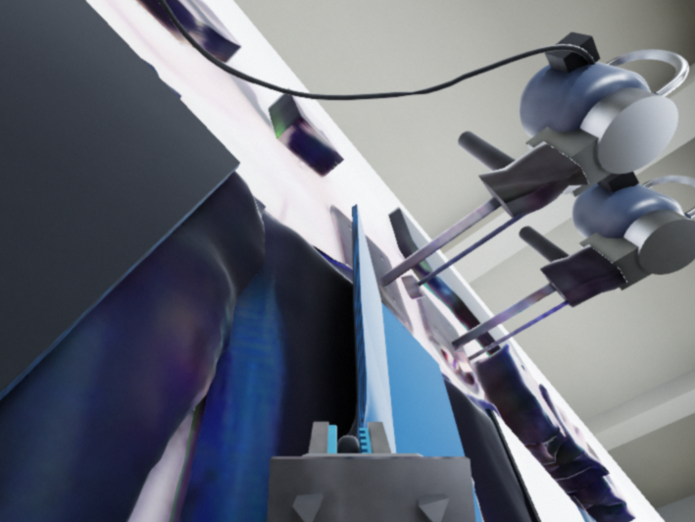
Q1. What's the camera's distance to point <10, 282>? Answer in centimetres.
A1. Approximately 13.7 centimetres.

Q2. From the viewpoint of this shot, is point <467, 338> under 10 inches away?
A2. no

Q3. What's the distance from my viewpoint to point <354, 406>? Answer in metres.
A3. Roughly 0.280 metres.

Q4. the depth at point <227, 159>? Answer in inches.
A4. Looks like 14.4 inches.

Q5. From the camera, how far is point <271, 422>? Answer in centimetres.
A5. It's roughly 21.0 centimetres from the lens.

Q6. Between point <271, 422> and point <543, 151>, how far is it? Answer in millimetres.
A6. Approximately 492 millimetres.

